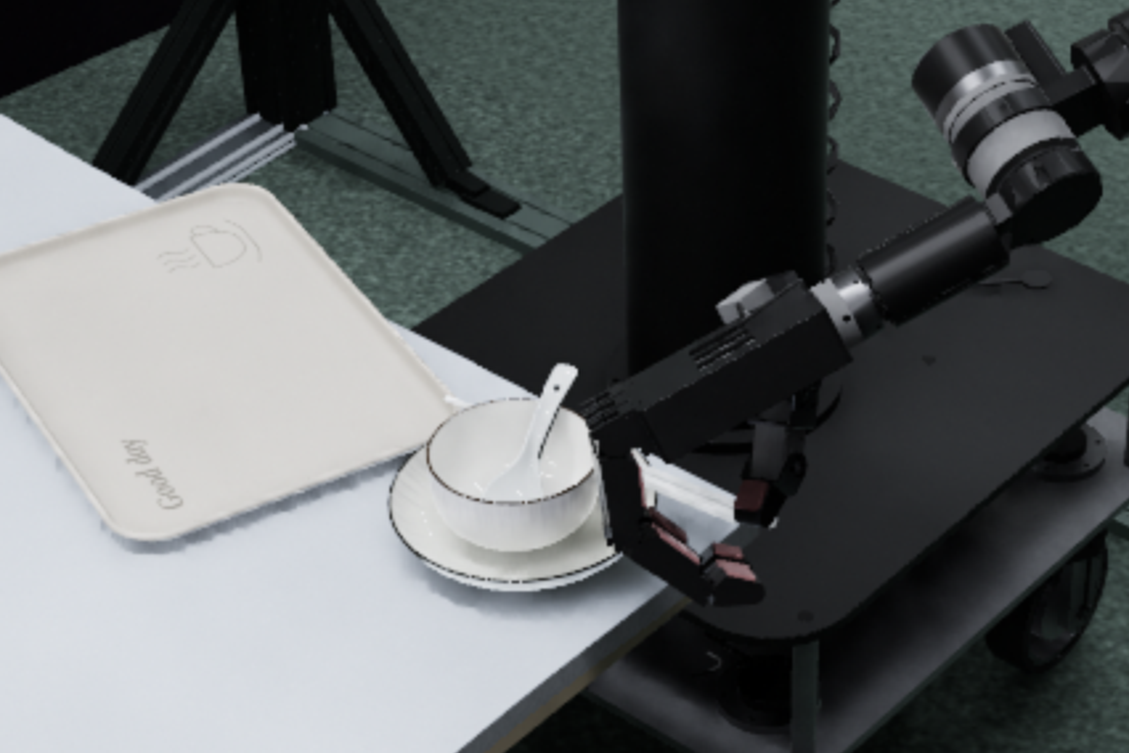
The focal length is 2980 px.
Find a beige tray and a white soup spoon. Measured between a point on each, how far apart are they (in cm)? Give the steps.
Beige tray: at (202, 380), depth: about 215.3 cm
White soup spoon: at (512, 486), depth: about 200.6 cm
Difference across the image: about 24.7 cm
Depth difference = 215.3 - 200.6 = 14.7 cm
Straight-line distance = sqrt(difference across the image^2 + depth difference^2) = sqrt(24.7^2 + 14.7^2) = 28.7 cm
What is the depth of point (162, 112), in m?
3.467
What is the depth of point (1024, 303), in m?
2.666
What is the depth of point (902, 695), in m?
2.462
